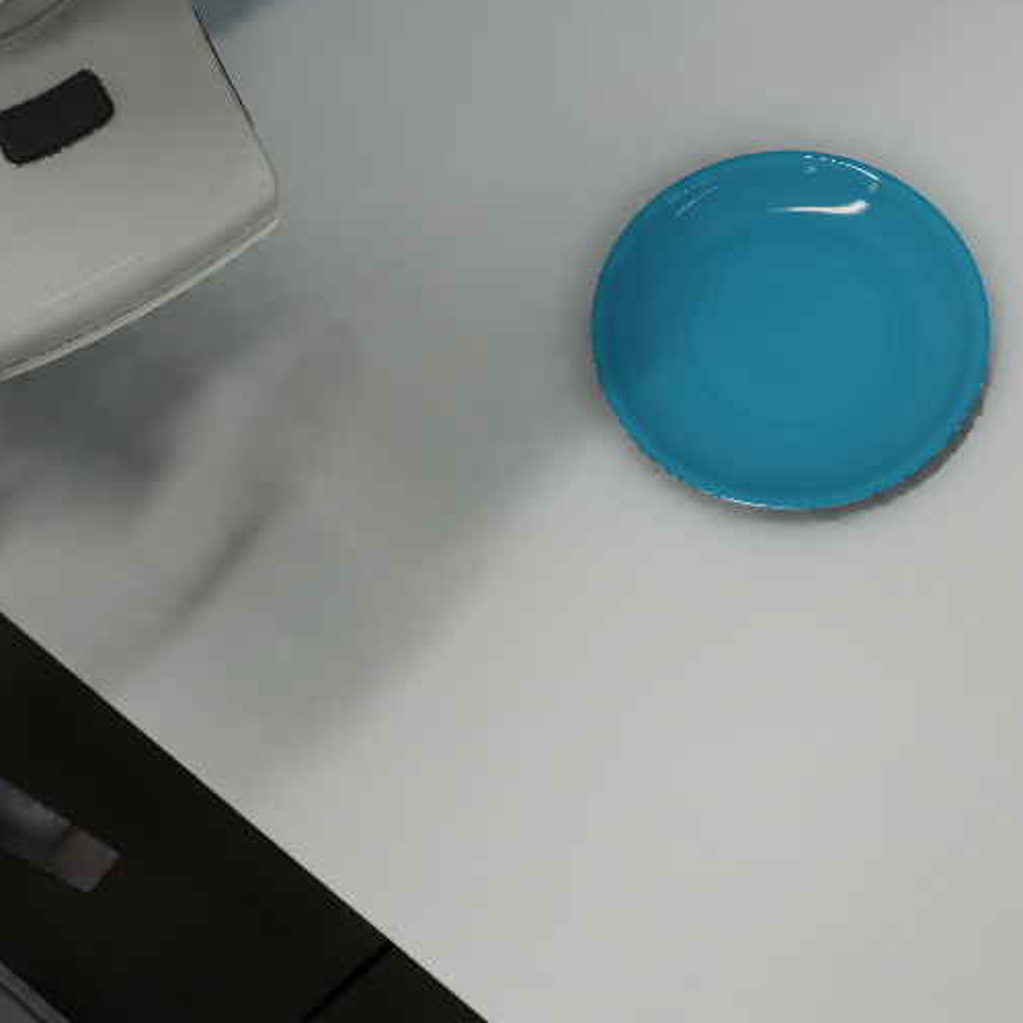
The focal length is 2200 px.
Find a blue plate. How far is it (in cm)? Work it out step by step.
Location: (857, 378)
Edges: (590, 330), (990, 330)
Size in pixels = 990 - 590 = 400 px
Physical size ≈ 10.0 cm
Distance from the camera = focal length * physical size / size in pixels = 2200 * 10.0 / 400 = 55.0 cm
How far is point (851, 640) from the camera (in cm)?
53.1
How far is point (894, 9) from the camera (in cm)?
59.3
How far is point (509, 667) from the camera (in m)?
0.539
